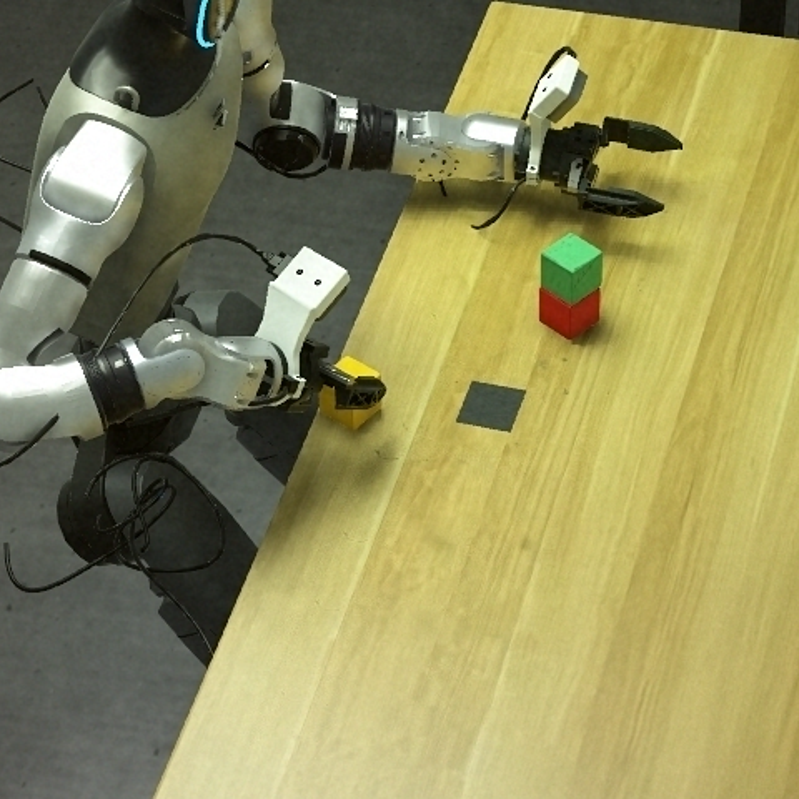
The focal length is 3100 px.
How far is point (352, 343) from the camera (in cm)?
280.4
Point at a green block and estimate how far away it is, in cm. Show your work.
Pixel: (560, 267)
Edge pixels: (543, 251), (599, 286)
Size in the image = √((599 - 543)² + (286 - 251)²) = 66 px
True size ≈ 6.2 cm
Distance = focal length × true size / size in the image = 3100 × 6.2 / 66 = 291.2 cm
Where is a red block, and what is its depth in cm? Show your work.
Pixel: (550, 312)
Edge pixels: (539, 312), (598, 314)
Size in the image = √((598 - 539)² + (314 - 312)²) = 59 px
True size ≈ 5.4 cm
Distance = focal length × true size / size in the image = 3100 × 5.4 / 59 = 283.7 cm
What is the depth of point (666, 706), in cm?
247.7
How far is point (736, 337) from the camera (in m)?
2.802
